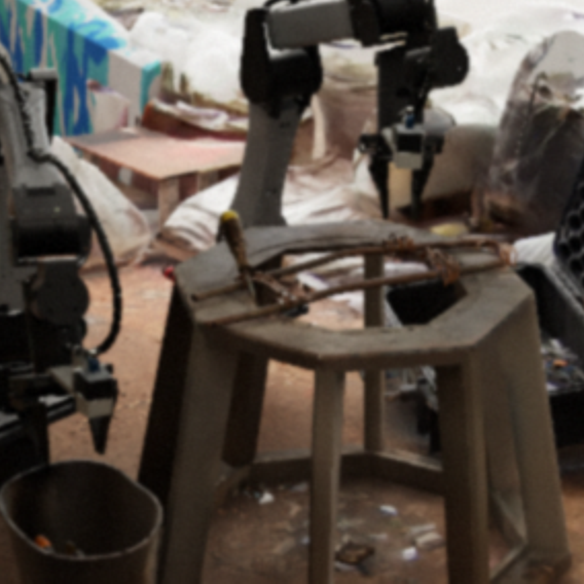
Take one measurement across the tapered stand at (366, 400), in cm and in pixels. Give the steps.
Actual size ≈ 47.1 cm
Endpoints: (152, 400), (549, 400)
Size in the image = 549 - 152 = 397 px
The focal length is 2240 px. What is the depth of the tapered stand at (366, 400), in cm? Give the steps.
Distance = focal length * actual size / size in the image = 2240 * 47.1 / 397 = 265.8 cm
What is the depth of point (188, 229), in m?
3.58
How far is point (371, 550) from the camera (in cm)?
270.6
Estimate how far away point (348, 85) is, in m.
3.62
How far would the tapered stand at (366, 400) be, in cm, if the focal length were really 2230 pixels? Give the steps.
Distance = focal length * actual size / size in the image = 2230 * 47.1 / 397 = 264.6 cm
